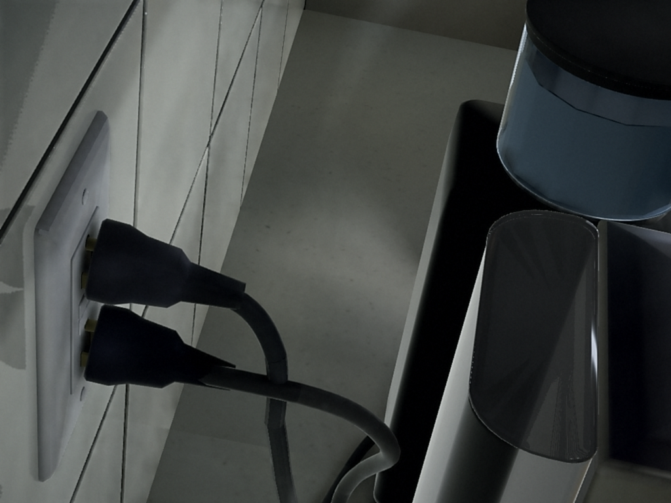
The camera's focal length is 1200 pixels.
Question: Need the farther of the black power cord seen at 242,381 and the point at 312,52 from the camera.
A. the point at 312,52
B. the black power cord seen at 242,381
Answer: A

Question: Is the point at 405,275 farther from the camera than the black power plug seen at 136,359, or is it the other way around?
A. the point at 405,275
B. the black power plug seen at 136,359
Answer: A

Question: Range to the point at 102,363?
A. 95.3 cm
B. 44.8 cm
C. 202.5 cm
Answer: B

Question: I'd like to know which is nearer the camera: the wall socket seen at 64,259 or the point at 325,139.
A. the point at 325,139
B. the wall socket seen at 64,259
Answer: B

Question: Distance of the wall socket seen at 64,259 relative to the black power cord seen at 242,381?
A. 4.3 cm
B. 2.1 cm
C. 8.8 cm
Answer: C

